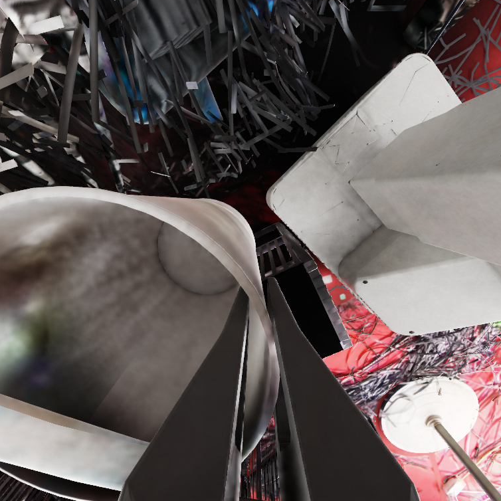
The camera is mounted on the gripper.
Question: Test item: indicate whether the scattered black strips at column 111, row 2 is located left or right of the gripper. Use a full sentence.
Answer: Measured against the claw, the scattered black strips at column 111, row 2 lies left.

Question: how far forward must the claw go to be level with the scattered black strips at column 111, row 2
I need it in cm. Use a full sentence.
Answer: Looking down the gripper's axis, the fingertips are behind the scattered black strips at column 111, row 2 by 27.9 cm.

